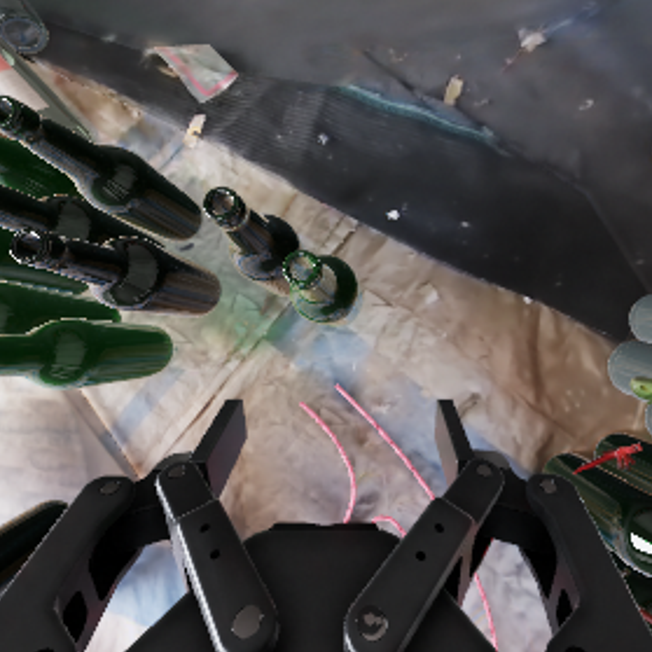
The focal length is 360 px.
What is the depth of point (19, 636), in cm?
7.5
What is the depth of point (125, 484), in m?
0.111
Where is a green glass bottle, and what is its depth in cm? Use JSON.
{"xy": [342, 304], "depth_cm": 34.0}
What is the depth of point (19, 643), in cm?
7.4
